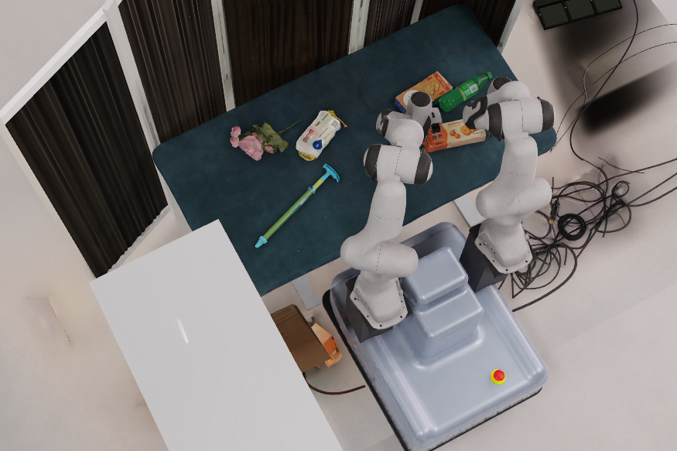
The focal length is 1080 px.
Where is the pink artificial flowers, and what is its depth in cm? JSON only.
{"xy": [263, 137], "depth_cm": 406.3}
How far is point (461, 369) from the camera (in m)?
4.17
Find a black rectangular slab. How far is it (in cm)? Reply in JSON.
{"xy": [548, 16], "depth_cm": 510.6}
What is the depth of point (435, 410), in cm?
411.0
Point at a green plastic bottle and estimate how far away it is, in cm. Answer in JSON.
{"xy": [449, 99], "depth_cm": 408.2}
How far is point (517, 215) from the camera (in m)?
3.67
